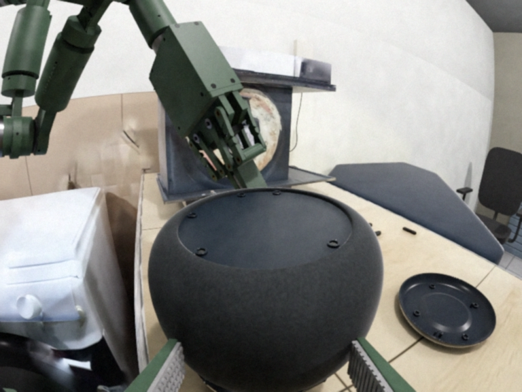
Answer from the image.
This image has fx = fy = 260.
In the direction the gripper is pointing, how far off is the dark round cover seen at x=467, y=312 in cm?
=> 11.4 cm.
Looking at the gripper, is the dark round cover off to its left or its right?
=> Right.
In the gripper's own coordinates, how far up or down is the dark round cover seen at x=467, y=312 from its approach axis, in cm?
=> 6.4 cm down.
